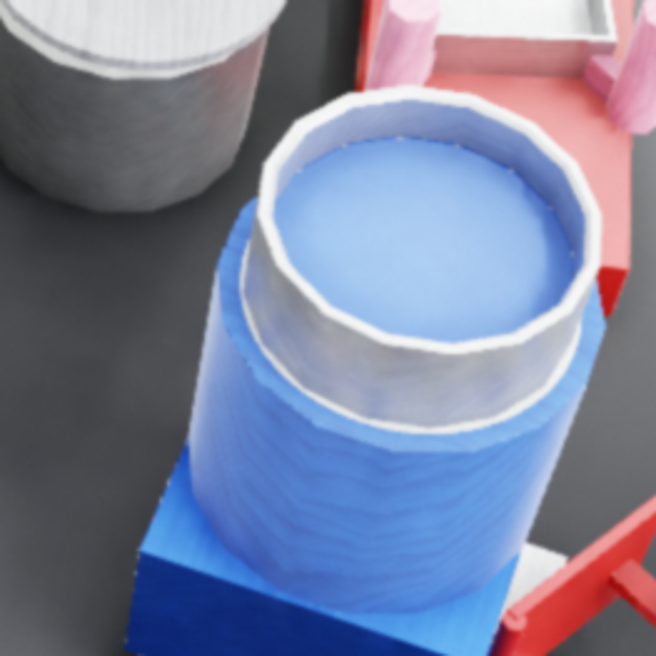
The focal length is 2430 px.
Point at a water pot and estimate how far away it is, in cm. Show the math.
Location: (427, 240)
Endpoints: (252, 228), (593, 285)
Size in the image = sqrt((593 - 252)^2 + (285 - 228)^2) = 346 px
True size ≈ 7.1 cm
Distance from the camera = focal length * true size / size in the image = 2430 * 7.1 / 346 = 49.9 cm
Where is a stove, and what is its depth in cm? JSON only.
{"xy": [283, 584], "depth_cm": 56.2}
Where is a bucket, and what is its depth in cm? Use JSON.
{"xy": [143, 140], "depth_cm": 68.1}
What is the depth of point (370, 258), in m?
0.518
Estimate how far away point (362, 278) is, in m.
0.515
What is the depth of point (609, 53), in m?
0.710
